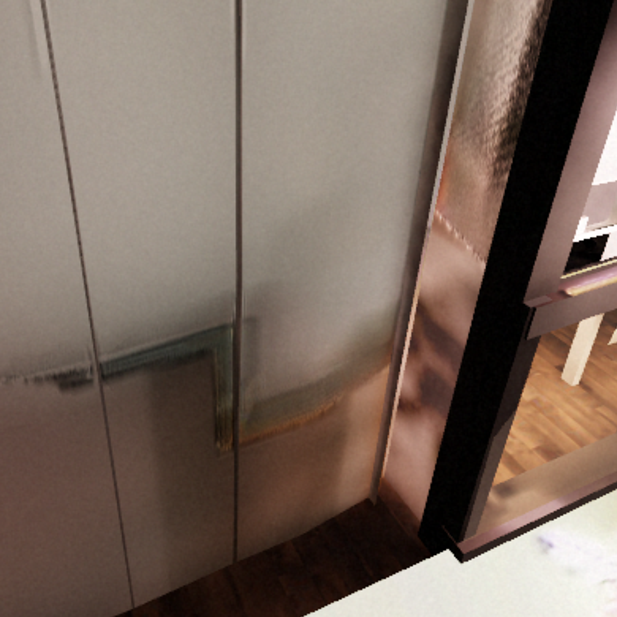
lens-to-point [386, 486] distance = 2.1 m
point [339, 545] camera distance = 1.9 m
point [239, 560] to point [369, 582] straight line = 0.4 m
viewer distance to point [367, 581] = 1.8 m
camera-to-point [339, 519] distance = 2.0 m
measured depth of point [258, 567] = 1.8 m
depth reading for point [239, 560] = 1.8 m
